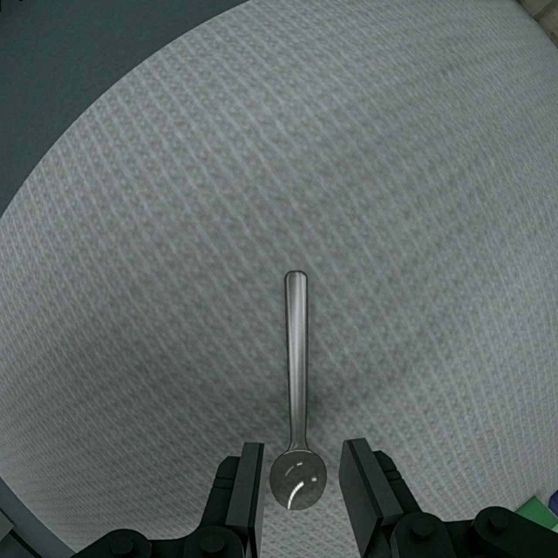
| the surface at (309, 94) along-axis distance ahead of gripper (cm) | 5 |
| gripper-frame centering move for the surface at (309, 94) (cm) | right by 1 and up by 15 |
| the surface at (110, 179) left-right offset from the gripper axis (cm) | left by 9 |
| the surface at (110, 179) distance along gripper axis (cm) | 5 |
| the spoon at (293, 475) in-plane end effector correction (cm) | left by 0 and down by 5 |
